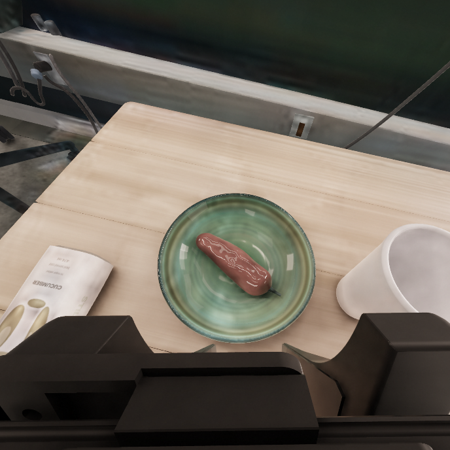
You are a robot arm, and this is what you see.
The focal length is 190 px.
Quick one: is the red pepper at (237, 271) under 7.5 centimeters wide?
Yep

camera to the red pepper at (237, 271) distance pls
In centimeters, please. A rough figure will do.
Roughly 25 centimeters

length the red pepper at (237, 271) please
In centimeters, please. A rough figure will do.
Roughly 12 centimeters

